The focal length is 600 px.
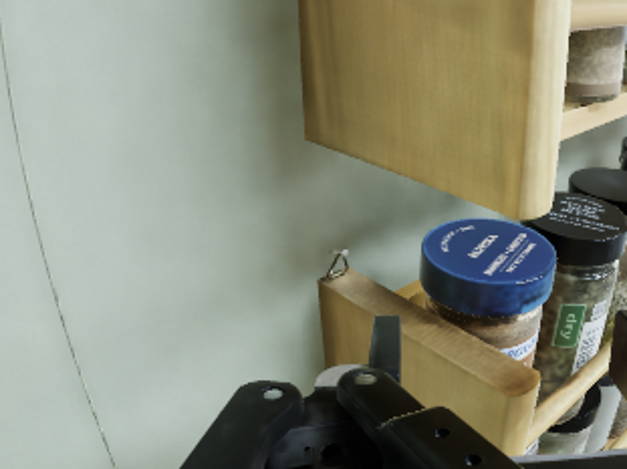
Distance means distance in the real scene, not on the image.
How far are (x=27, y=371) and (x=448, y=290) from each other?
143mm

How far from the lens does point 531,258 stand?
20.2cm

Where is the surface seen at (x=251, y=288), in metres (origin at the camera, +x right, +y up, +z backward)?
(-0.023, -0.020, -0.220)

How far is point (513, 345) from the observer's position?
0.204 m

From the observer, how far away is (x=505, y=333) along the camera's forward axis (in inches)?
7.91

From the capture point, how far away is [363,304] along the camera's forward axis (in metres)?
0.222

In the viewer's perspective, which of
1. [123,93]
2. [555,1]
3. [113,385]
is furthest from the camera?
[113,385]

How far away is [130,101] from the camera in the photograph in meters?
0.169

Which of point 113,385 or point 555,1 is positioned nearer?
point 555,1

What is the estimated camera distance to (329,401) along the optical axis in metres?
0.121

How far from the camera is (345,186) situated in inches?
9.17

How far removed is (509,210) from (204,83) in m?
0.100

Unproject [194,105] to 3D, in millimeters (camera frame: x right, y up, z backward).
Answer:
(-38, 40, -183)

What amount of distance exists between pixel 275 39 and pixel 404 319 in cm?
10.8

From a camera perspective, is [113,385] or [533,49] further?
[113,385]

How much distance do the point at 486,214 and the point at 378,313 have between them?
114 mm

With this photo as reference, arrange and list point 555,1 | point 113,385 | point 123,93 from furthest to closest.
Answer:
point 113,385 → point 123,93 → point 555,1

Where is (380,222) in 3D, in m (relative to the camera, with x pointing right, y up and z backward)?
(0.028, 0.005, -0.252)

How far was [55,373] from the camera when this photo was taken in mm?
180

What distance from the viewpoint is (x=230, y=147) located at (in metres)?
0.196

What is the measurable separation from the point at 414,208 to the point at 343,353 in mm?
72

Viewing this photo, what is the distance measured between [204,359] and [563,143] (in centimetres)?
24.2
